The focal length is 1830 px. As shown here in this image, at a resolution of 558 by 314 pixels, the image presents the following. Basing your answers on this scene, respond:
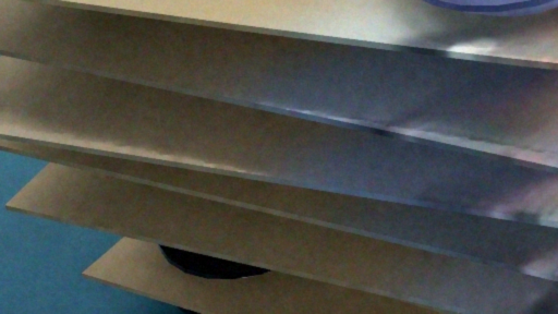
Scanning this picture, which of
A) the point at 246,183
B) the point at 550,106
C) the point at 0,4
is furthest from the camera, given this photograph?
the point at 0,4

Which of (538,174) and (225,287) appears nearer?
(538,174)

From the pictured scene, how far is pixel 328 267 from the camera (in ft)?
3.126

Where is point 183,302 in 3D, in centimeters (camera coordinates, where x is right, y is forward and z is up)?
(-5.6, 107.7, -8.6)

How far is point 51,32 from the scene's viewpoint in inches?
38.92

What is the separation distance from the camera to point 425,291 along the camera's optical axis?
0.920 meters

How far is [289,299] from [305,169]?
0.178m

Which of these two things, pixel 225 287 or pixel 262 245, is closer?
pixel 262 245

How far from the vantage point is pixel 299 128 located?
0.927 metres

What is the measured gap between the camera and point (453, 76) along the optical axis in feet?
2.839

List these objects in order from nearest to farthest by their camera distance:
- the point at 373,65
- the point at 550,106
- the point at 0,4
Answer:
the point at 550,106 < the point at 373,65 < the point at 0,4

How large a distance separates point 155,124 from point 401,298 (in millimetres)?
159

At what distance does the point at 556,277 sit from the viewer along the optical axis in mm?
851

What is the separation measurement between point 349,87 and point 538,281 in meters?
0.137

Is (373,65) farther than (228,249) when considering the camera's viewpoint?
No

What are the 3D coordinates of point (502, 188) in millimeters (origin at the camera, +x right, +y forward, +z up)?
(104, 849, -14)

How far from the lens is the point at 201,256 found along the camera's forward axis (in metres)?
1.104

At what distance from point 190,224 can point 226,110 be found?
0.280ft

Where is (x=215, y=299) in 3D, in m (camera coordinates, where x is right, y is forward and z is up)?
(-0.037, 1.073, -0.083)

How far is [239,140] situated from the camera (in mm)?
931

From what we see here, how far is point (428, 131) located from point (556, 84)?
6.3 centimetres

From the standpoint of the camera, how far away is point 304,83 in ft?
2.922

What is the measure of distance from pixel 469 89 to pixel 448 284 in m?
0.116
